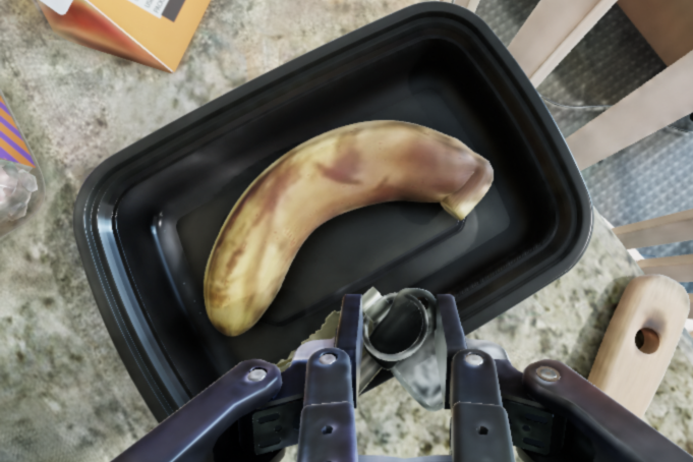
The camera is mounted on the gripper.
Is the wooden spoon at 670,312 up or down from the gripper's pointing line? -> For pointing at the wooden spoon at 670,312, the required vertical shift in gripper coordinates is down.
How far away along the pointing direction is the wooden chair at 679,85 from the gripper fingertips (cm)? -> Approx. 13.3 cm.
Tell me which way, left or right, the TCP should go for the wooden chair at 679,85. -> That's right.
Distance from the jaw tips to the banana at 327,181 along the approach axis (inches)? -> Still 2.2 in.
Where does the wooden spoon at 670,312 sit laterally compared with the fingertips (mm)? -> Should be 140 mm to the right.
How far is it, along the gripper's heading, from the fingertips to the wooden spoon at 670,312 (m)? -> 0.050 m forward.
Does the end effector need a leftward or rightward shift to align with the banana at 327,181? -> Left!
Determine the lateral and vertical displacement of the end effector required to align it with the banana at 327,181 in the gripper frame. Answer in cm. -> Move 3.4 cm to the left and 3.9 cm up.
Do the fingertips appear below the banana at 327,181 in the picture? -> Yes.
